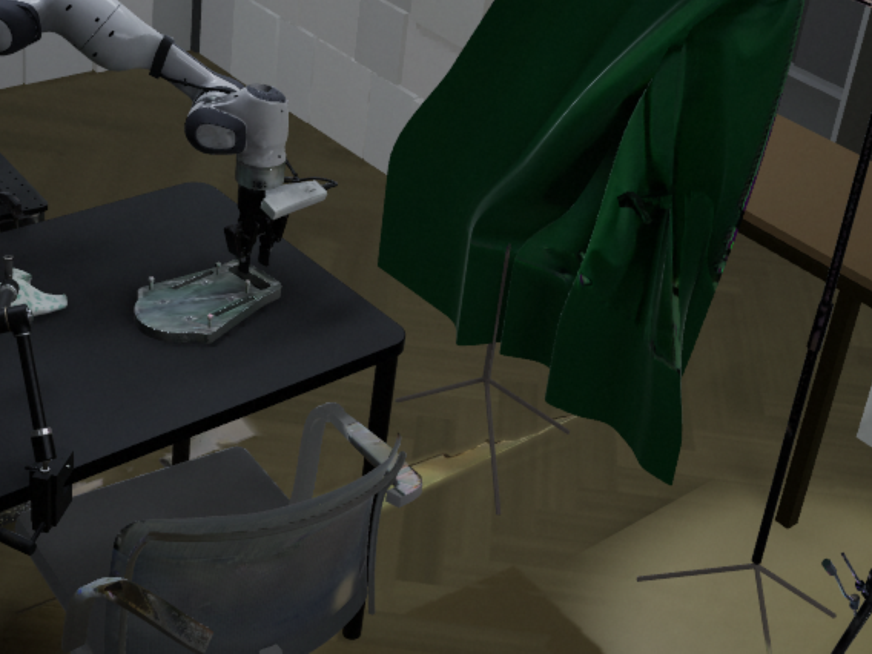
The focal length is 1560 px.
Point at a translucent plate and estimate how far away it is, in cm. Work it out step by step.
Location: (183, 304)
Edges: (133, 319), (280, 289)
Size in the image = √((280 - 133)² + (319 - 289)²) = 150 px
Real size ≈ 28.0 cm
Depth = focal length · real size / size in the image = 1560 · 28.0 / 150 = 291.2 cm
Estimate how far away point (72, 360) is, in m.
2.631
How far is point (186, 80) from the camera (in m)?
2.824
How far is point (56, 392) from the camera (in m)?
2.547
